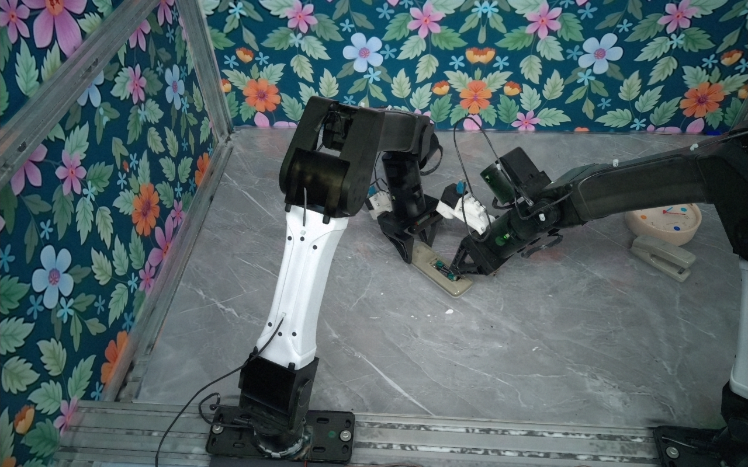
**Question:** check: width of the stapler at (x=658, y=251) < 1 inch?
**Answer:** nope

